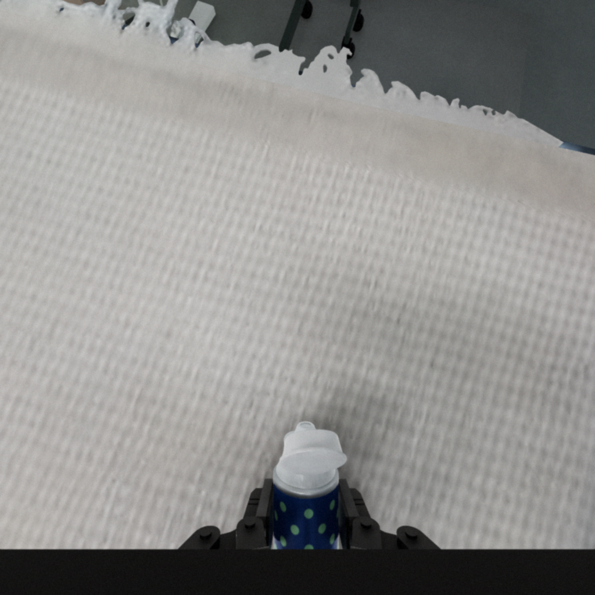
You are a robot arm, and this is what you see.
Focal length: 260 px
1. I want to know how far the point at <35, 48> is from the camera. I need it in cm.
22.1
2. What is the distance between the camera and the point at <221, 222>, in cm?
20.1
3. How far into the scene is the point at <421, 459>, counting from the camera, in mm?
178
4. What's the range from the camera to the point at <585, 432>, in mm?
180
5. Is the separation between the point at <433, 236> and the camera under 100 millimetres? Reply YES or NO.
NO
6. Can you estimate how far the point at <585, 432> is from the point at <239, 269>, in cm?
27.0
